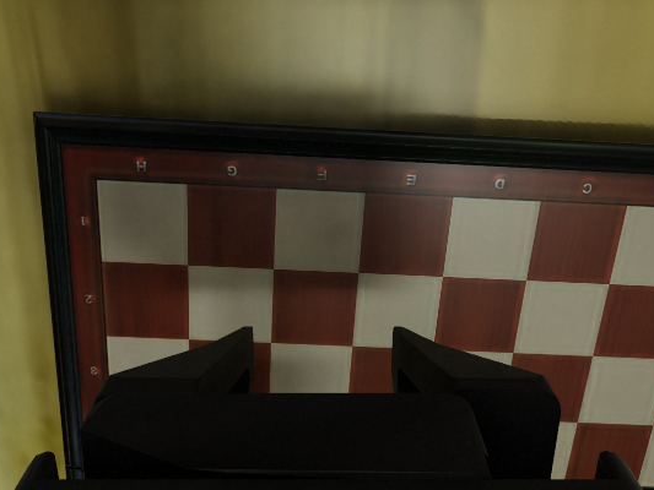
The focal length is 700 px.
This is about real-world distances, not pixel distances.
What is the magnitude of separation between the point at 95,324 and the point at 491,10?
206mm

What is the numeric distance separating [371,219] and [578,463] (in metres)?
0.16

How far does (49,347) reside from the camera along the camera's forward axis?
1.072ft

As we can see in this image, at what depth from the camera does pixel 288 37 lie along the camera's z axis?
0.908 feet

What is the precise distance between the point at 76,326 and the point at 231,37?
0.447 ft

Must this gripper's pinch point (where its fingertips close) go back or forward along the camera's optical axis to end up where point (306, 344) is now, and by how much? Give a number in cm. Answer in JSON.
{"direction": "forward", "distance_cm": 8.9}

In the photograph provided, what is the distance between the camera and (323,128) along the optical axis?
0.27m

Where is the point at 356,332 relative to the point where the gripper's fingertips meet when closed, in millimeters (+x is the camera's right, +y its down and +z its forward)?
(14, 7, 88)

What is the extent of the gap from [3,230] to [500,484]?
262 mm

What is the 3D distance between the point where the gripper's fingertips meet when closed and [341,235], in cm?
7.9

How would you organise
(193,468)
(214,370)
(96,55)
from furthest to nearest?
(96,55)
(214,370)
(193,468)

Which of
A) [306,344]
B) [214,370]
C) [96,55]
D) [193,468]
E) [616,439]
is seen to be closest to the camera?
[193,468]

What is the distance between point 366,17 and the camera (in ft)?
0.90

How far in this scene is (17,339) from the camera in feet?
1.07

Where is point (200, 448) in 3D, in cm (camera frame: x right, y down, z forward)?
(-2.2, 3.5, 12.0)

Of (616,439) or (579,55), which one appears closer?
(579,55)

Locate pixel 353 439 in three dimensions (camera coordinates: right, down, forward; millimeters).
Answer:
(5, 33, 119)

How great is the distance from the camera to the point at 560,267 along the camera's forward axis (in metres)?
0.29

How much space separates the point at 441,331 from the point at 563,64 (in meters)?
0.12

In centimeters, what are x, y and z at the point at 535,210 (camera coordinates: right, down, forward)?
(8.3, -1.4, 28.0)

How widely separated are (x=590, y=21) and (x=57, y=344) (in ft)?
0.84

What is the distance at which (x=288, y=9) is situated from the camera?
27.3 cm

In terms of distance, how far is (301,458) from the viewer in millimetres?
116

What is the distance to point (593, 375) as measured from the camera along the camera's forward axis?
0.31 metres

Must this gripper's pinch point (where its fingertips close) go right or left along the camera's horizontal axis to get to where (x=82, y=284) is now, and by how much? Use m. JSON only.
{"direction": "left", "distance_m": 0.100}

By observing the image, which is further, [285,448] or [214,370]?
[214,370]

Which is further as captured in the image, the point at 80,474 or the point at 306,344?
the point at 80,474
